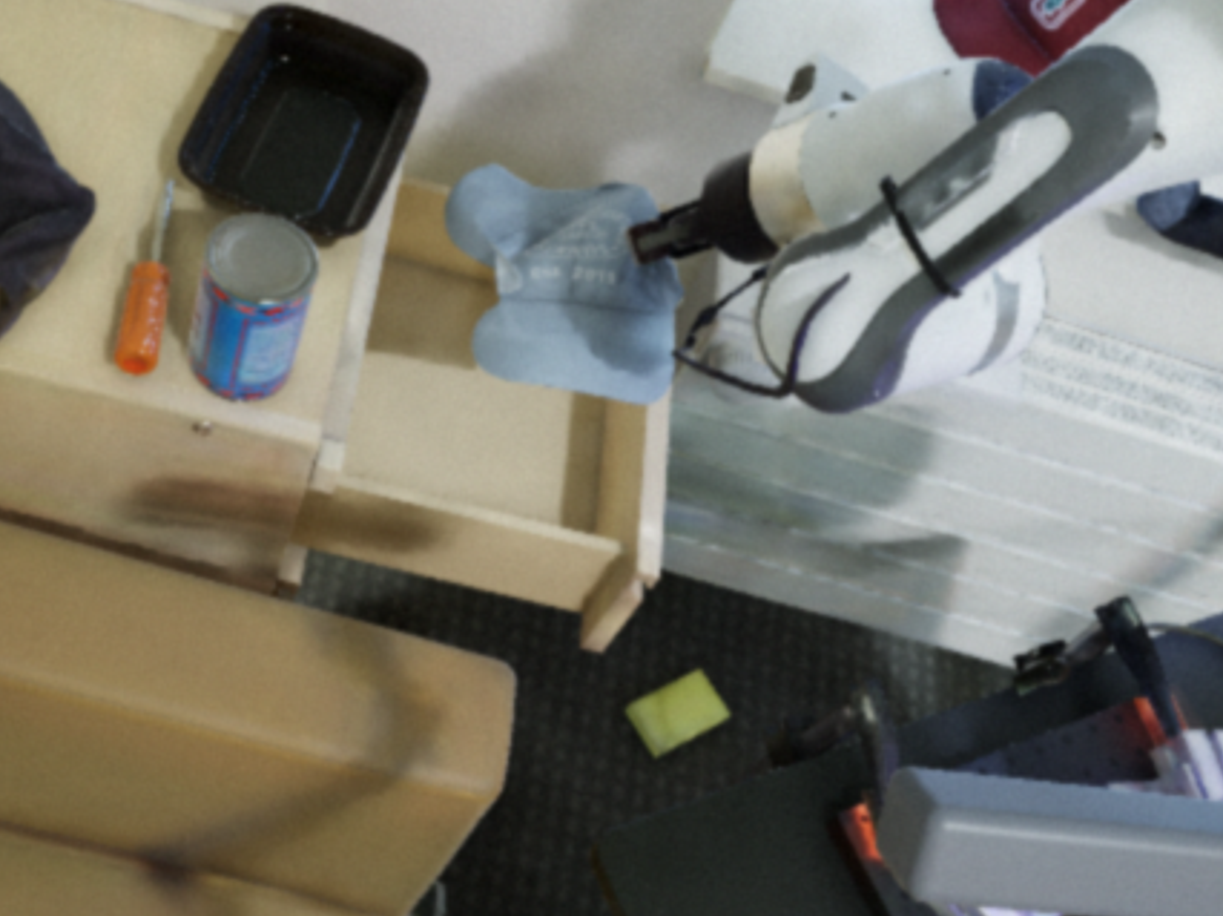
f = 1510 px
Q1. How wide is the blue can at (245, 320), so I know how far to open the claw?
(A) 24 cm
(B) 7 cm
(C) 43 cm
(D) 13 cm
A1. (B)

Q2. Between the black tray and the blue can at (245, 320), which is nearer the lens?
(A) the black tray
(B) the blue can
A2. (B)

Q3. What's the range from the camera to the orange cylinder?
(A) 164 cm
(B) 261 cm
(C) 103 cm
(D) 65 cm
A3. (C)

